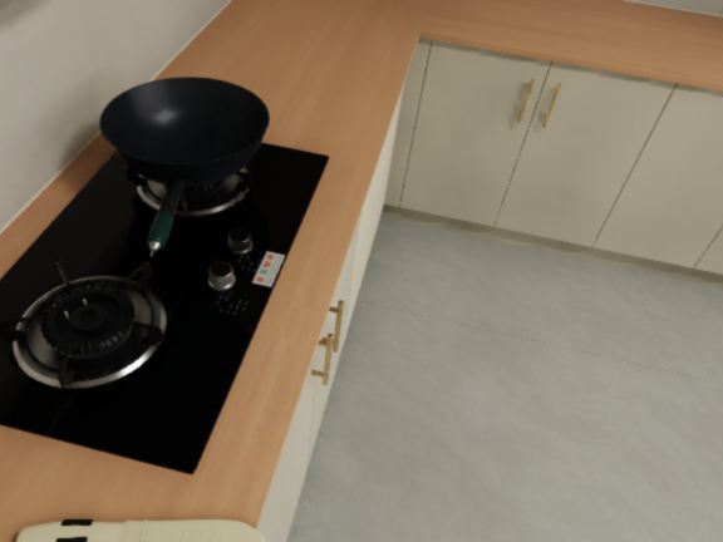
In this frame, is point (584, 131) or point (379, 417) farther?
point (584, 131)

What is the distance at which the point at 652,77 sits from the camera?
1.76 m

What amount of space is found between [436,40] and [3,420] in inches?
61.15

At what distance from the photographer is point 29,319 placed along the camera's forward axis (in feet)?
2.74

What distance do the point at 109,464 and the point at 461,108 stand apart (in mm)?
1577

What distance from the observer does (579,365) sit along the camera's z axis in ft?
6.45

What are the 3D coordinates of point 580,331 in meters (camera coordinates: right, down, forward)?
(0.749, 0.208, 2.071)

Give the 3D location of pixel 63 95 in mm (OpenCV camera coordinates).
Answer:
(-568, -333, 1117)

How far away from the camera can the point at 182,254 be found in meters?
1.02

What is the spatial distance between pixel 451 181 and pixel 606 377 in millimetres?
838

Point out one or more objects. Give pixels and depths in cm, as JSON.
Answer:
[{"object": "wok", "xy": [165, 146], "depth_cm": 115.7}]

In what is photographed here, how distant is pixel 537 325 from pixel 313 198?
46.46 inches

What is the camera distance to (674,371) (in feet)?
6.53

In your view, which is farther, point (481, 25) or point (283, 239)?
point (481, 25)

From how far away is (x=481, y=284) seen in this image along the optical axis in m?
2.19

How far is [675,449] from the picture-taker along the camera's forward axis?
5.843 feet

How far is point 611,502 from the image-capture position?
64.62 inches
